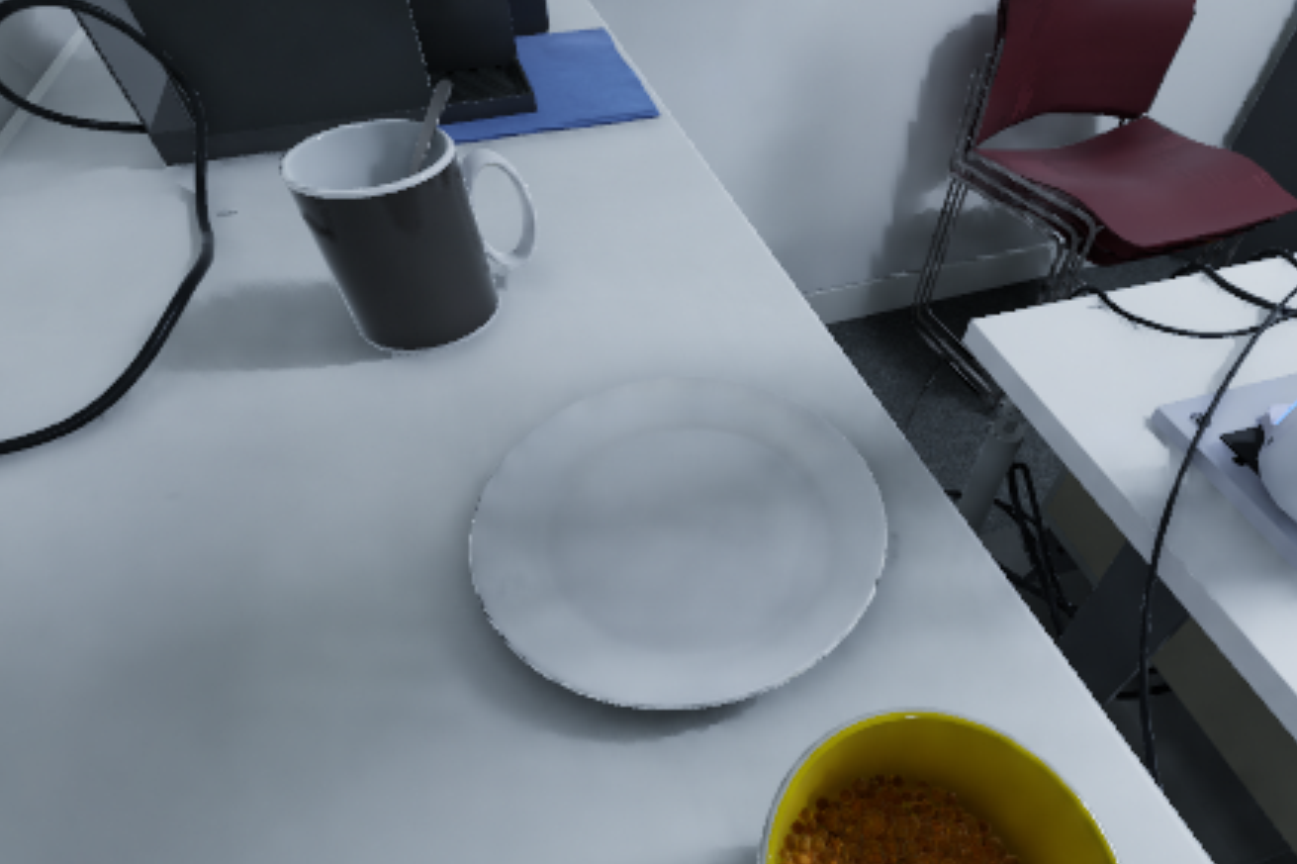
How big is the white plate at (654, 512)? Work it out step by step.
Actual size ≈ 18.7 cm
Opposite edges: (468, 543), (887, 543)
Apparent size = 887 − 468 = 419 px
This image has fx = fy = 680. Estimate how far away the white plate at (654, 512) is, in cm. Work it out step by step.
Depth = focal length × actual size / apparent size = 680 × 18.7 / 419 = 30.3 cm
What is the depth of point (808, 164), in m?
1.563
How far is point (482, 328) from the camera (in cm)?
42.6
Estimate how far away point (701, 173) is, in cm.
56.5
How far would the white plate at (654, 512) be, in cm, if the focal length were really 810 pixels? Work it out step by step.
Depth = focal length × actual size / apparent size = 810 × 18.7 / 419 = 36.2 cm
